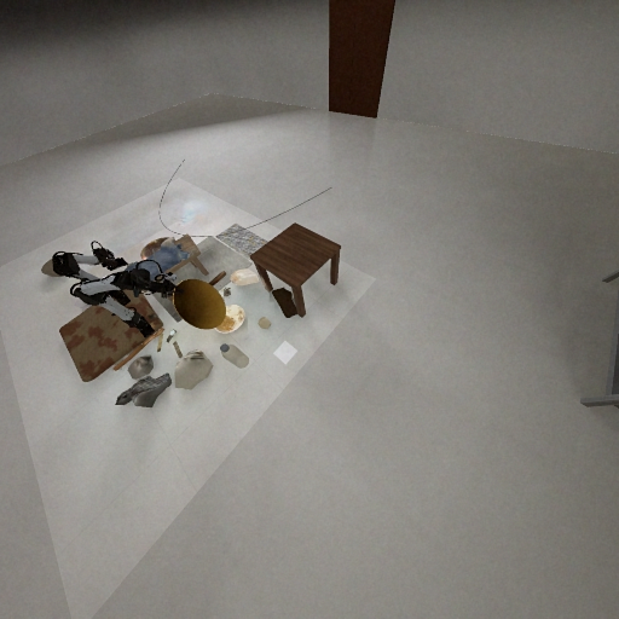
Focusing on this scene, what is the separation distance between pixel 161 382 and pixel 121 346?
0.451 metres

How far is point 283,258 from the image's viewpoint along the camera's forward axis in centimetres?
120.9

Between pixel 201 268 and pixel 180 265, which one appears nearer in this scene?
pixel 180 265

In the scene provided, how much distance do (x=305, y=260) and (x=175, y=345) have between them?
1.075 m

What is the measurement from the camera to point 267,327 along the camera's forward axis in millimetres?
1352

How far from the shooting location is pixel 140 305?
4.893ft

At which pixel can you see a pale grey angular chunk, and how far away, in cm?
(184, 376), 117.1 cm

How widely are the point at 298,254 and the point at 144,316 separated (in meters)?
1.241

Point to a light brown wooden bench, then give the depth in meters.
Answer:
[186,239], 1.518 meters

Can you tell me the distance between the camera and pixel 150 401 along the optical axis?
44.66 inches

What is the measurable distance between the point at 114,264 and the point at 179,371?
1.129 m

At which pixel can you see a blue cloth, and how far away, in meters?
(171, 252), 1.449 meters

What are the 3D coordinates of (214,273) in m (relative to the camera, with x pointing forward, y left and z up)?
(1.675, 0.824, 0.310)

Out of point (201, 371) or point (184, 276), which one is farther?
point (184, 276)

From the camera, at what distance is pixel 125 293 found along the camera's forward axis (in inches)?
61.79

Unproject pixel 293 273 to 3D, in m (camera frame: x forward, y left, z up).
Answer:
(1.134, 0.096, 0.210)

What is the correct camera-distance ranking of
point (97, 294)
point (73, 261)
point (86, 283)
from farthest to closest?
1. point (73, 261)
2. point (97, 294)
3. point (86, 283)

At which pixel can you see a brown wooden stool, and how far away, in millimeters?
(288, 250), 1240 millimeters

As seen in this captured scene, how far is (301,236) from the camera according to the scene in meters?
1.302

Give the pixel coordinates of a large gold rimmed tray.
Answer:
[196, 311]

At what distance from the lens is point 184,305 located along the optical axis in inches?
42.81

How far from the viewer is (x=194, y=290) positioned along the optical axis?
45.98 inches
